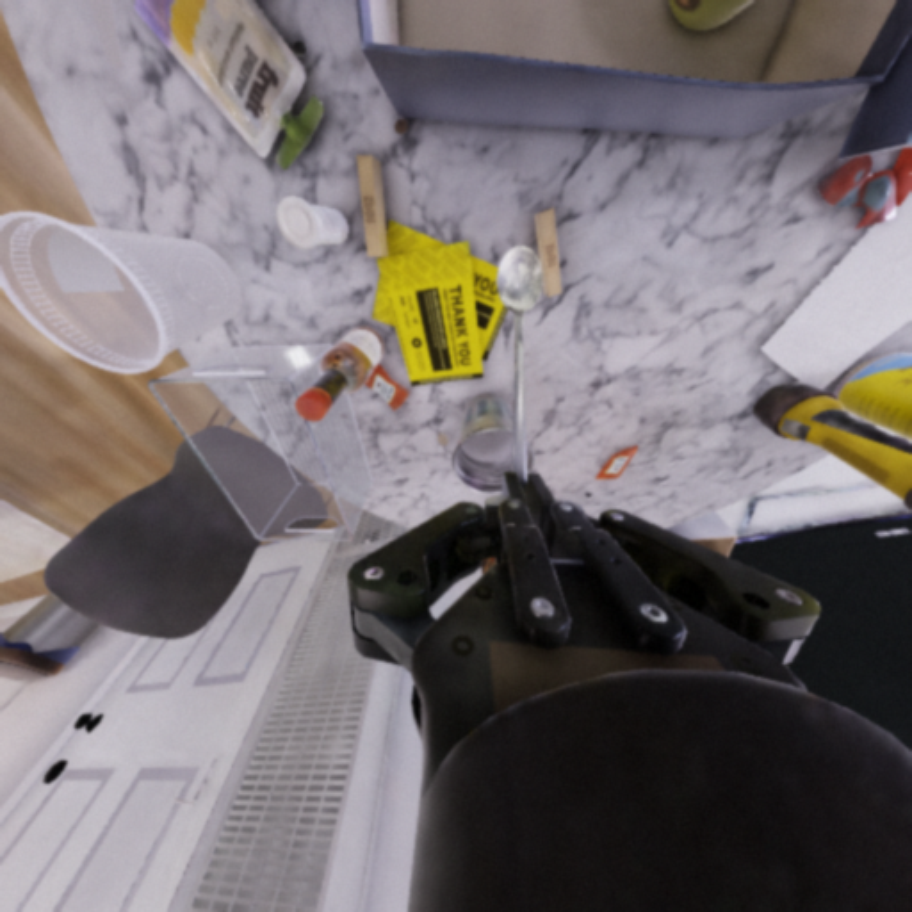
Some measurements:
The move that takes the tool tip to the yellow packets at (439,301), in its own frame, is seven centimetres to the left, thirteen centimetres up and twenty-four centimetres forward.
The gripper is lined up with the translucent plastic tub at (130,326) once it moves thirty-eight centimetres to the left and ten centimetres up.
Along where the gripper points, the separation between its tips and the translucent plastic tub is seventeen centimetres.
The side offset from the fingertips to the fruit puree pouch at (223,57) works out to twenty-three centimetres to the left.
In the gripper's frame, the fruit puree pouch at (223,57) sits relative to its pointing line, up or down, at thirty centimetres up.
